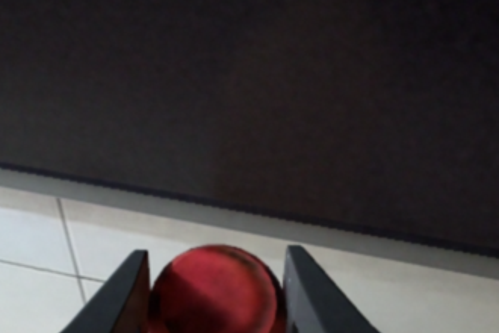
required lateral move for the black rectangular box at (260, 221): right
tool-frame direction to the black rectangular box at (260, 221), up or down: down
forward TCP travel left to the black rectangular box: 0.109 m
